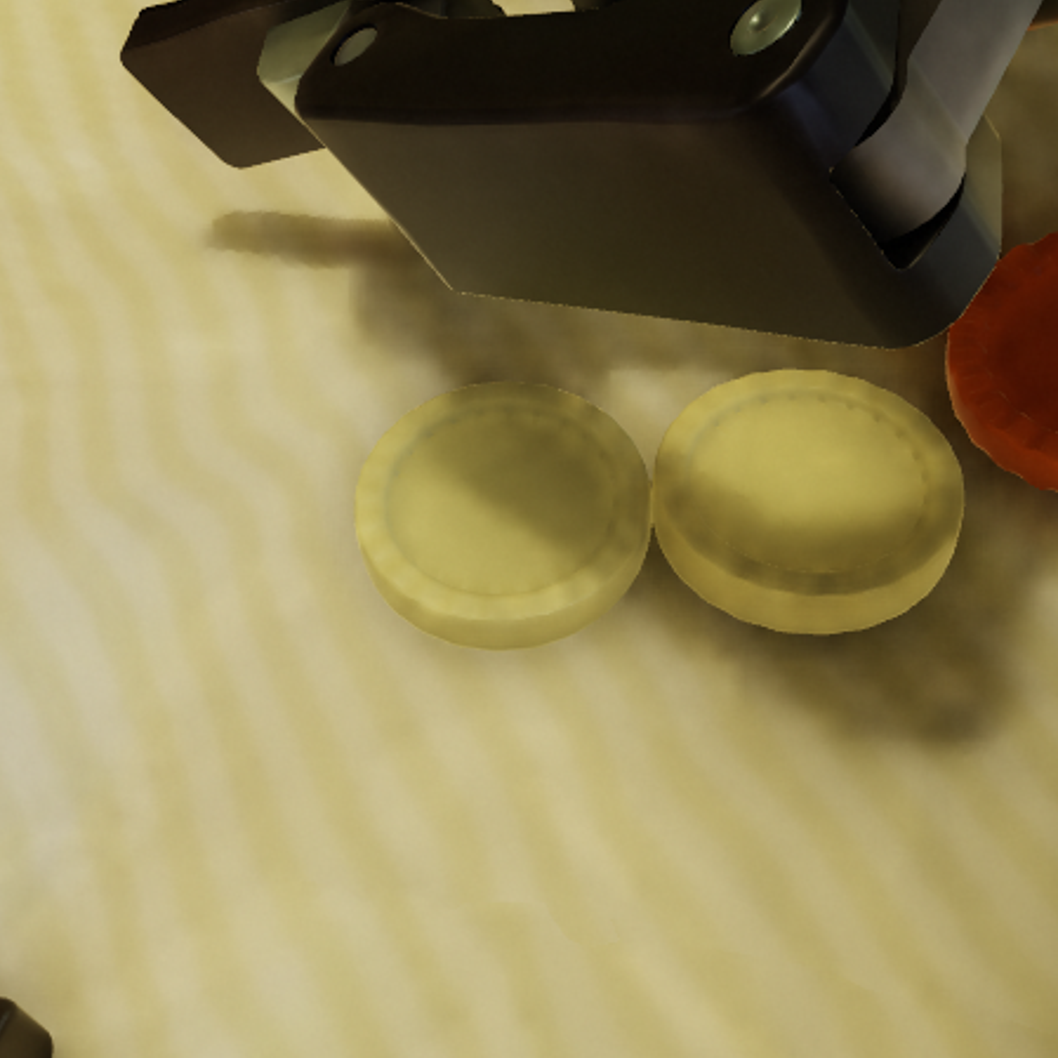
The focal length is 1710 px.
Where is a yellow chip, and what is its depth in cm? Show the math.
Position in the image: (804, 545)
Opposite edges: (653, 501), (963, 501)
Apparent size = 963 − 653 = 310 px
Real size ≈ 3.2 cm
Distance = focal length × real size / apparent size = 1710 × 3.2 / 310 = 17.7 cm
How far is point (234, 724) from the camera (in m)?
0.186
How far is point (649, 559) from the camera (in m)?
0.185
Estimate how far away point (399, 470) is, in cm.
19.1
